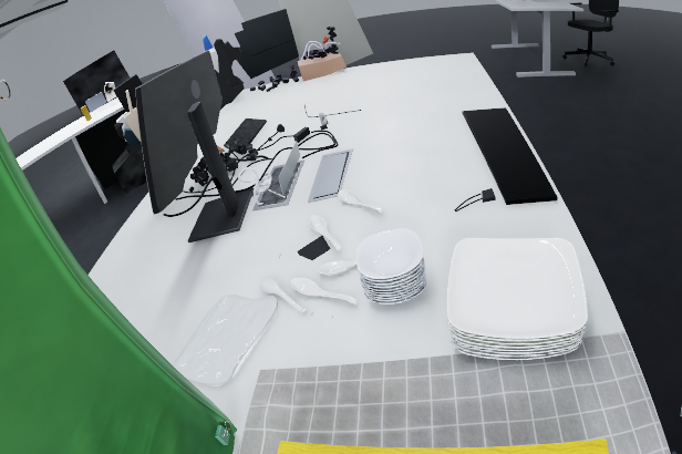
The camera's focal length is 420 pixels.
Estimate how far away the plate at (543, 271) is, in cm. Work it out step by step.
True size ≈ 23.8 cm
Edge pixels: (447, 288), (584, 288)
Size in the image = 584 - 447 = 137 px
Distance from the camera = focal length × true size / size in the image = 420 × 23.8 / 137 = 73.0 cm
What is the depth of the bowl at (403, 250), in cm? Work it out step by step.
True size ≈ 12.6 cm
Edge pixels: (356, 261), (422, 246)
Size in the image = √((422 - 356)² + (261 - 246)²) = 68 px
Distance from the camera = focal length × true size / size in the image = 420 × 12.6 / 68 = 77.8 cm
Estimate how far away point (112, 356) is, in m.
0.389
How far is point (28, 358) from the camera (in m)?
0.272
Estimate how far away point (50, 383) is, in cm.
29.4
